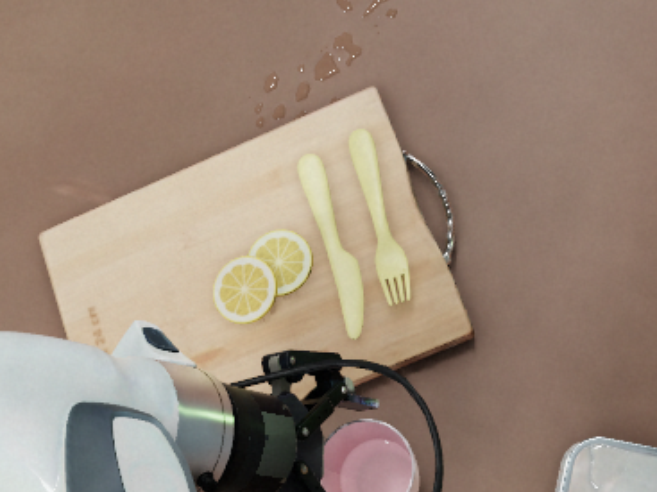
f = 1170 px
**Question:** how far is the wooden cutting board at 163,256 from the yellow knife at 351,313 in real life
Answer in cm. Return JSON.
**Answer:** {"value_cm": 18}

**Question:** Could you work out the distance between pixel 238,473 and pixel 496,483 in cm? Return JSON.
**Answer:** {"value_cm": 27}

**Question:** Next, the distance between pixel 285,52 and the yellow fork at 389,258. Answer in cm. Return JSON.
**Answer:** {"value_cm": 23}

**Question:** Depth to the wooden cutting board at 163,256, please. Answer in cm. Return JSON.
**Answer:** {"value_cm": 103}

